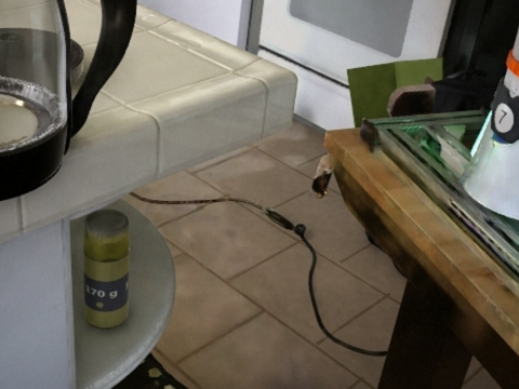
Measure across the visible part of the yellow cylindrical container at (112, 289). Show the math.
Actual span: about 5.4 cm
Edge pixels: (84, 289), (128, 289)
Span in pixels = 128 - 84 = 44 px
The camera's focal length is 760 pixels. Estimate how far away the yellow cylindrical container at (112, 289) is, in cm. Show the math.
Depth = focal length * actual span / span in pixels = 760 * 5.4 / 44 = 93.3 cm
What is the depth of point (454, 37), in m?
2.305
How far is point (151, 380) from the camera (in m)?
1.111
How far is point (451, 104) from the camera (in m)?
2.027
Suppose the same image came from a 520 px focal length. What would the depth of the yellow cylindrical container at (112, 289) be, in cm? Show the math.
Depth = focal length * actual span / span in pixels = 520 * 5.4 / 44 = 63.8 cm
